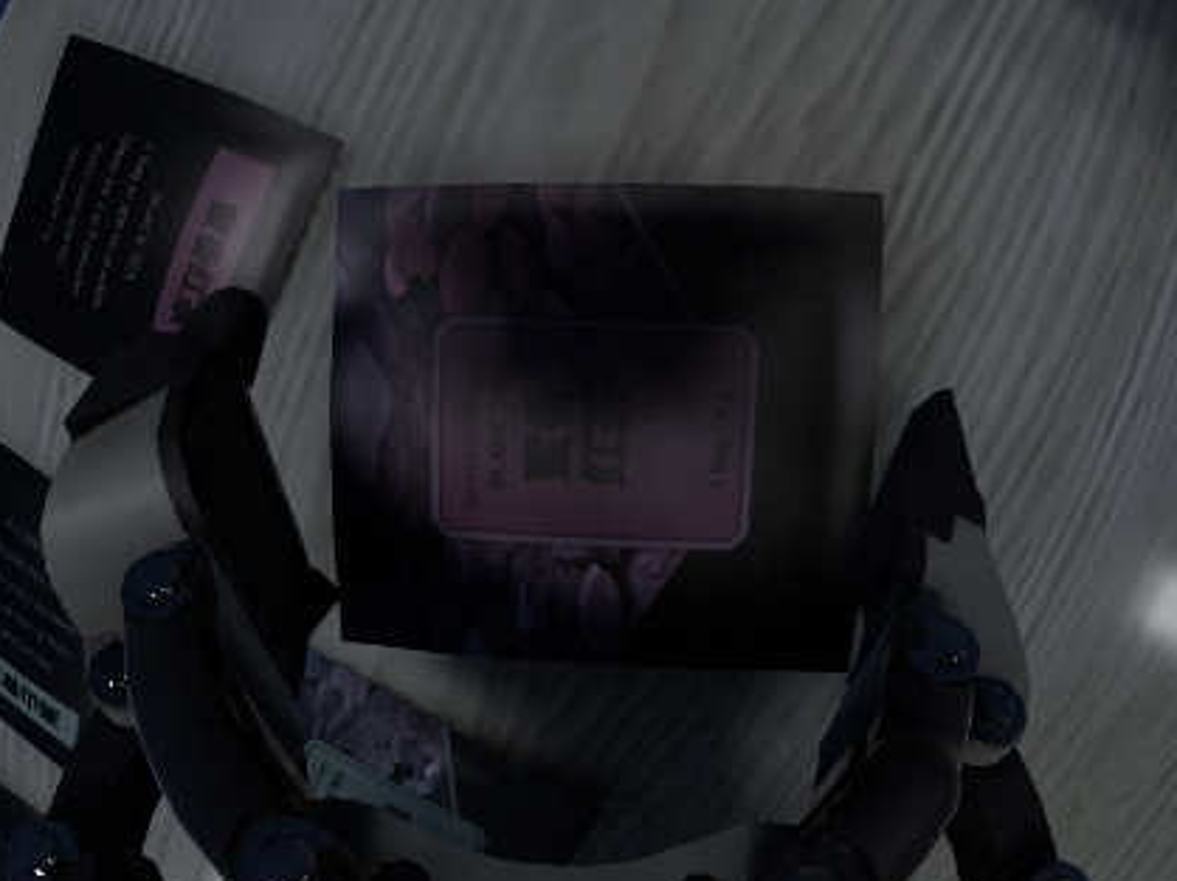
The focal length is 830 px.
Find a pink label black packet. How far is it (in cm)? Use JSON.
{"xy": [511, 403], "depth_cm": 13.0}
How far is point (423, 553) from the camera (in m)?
0.14
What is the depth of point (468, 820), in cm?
18.6
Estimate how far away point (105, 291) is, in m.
0.18
